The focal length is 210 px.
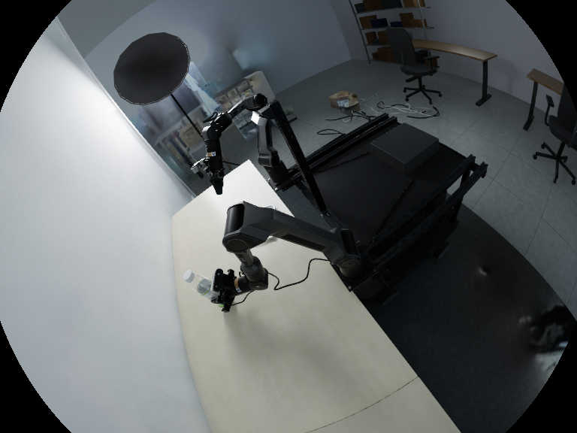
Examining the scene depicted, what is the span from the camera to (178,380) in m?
0.531

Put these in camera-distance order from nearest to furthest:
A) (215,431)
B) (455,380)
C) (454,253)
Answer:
(215,431) → (455,380) → (454,253)

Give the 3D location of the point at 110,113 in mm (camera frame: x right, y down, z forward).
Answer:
(-1411, -811, 1106)

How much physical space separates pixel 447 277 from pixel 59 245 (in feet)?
6.364

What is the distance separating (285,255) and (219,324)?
38.3cm

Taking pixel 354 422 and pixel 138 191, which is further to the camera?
pixel 138 191

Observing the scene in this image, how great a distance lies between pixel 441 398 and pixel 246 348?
45.96 inches

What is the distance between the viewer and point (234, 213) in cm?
43.9

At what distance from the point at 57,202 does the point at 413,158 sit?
1.422m

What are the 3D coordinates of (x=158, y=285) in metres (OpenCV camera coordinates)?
(-0.603, 0.320, 0.820)

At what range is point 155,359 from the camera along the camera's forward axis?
513mm

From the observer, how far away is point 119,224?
774mm

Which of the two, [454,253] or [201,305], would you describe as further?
[454,253]

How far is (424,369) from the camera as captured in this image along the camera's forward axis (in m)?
0.815

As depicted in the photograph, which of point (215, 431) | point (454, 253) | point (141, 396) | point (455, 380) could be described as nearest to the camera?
point (141, 396)

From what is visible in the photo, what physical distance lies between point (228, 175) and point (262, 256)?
29.49 inches

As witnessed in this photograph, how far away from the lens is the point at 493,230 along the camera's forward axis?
3.442 ft

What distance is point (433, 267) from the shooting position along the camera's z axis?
3.806 ft

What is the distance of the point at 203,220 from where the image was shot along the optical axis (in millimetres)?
1176

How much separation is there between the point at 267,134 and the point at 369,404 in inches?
41.94

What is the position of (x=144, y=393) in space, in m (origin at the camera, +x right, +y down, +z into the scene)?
(-0.434, 0.534, 0.369)

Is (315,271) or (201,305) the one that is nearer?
(315,271)

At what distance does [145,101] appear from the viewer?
1484 mm
